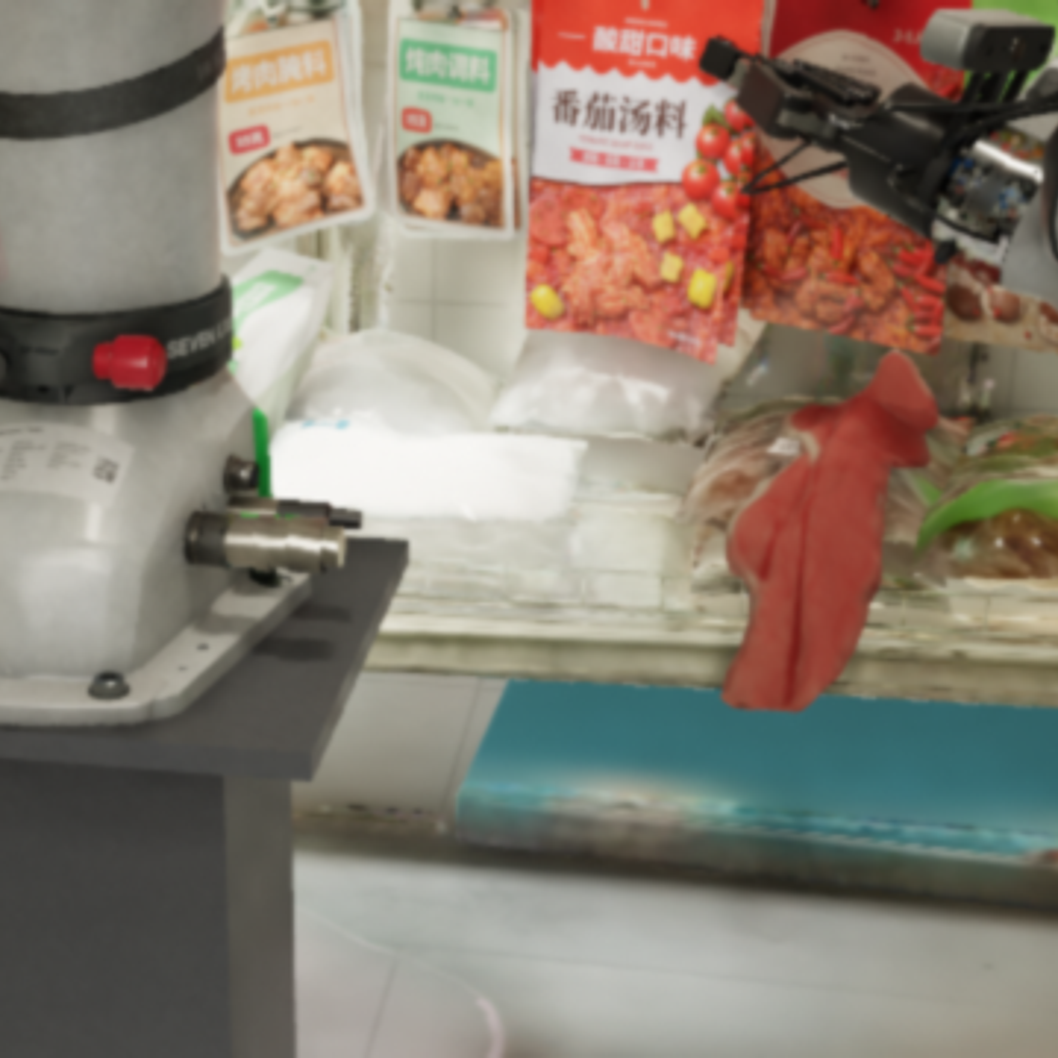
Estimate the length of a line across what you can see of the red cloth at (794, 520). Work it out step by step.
Actual size ≈ 8.9 cm
Endpoints: (747, 501), (881, 555)
Apparent size = √((881 − 747)² + (555 − 501)²) = 144 px
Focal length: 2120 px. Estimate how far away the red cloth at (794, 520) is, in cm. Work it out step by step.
Depth = focal length × actual size ÷ apparent size = 2120 × 8.9 ÷ 144 = 131.0 cm
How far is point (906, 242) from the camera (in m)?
1.406
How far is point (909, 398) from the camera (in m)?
1.399
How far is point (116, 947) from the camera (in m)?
0.915
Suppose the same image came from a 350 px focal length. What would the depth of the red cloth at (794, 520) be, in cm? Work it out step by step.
Depth = focal length × actual size ÷ apparent size = 350 × 8.9 ÷ 144 = 21.6 cm
